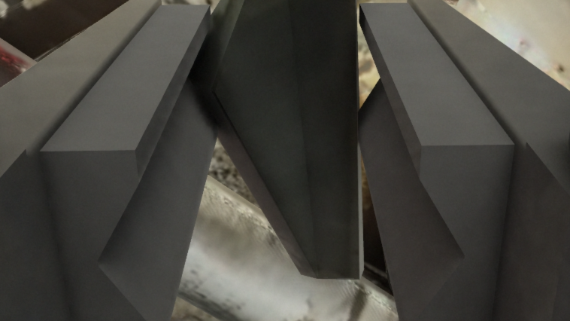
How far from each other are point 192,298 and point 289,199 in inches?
4.69

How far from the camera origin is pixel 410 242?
7.0cm

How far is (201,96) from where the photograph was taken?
0.359ft

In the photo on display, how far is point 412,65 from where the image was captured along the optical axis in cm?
7.4

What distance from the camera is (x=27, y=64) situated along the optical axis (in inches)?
7.93

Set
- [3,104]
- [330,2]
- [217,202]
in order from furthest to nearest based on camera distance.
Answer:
[217,202] → [330,2] → [3,104]

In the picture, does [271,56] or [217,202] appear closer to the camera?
[271,56]

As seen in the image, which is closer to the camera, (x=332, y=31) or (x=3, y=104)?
(x=3, y=104)

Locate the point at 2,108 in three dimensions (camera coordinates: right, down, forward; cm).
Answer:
(-2.5, -0.5, 6.1)

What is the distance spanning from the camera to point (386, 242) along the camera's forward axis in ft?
0.249

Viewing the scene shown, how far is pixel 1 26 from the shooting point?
8.41 inches

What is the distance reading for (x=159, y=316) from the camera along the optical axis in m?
0.064

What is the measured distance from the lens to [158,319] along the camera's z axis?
2.50 inches

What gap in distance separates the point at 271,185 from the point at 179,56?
39 mm

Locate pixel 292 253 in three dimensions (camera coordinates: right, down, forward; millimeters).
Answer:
(2, 17, 128)

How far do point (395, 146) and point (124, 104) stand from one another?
3.8 centimetres

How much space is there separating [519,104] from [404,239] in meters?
0.019

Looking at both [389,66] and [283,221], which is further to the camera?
[283,221]

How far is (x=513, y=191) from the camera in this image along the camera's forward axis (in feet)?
0.179

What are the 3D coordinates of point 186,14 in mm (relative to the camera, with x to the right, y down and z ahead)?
(-14, -21, 99)

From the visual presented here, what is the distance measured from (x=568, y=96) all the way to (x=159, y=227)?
43mm

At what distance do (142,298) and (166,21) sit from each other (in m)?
0.045

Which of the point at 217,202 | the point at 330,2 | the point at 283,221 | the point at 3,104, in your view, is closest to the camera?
the point at 3,104
